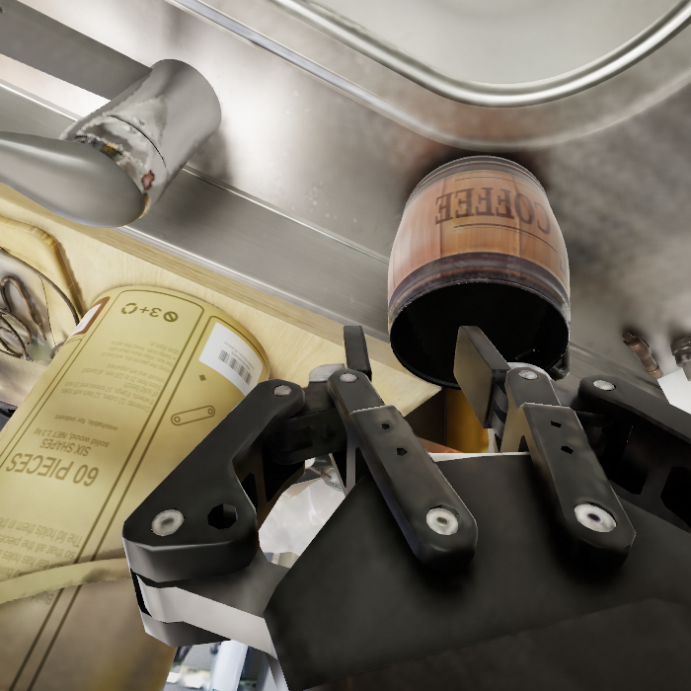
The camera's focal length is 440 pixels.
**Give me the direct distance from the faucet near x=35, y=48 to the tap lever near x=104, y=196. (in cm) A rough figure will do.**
8 centimeters

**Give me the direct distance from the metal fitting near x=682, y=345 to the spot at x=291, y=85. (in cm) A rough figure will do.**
33 centimeters

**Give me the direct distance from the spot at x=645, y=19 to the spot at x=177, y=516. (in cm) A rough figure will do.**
28 centimeters

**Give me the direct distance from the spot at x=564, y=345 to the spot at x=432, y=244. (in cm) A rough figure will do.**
8 centimeters

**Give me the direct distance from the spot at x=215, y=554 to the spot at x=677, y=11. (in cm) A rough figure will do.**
27 centimeters

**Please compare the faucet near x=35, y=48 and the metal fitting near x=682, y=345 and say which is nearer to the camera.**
the faucet

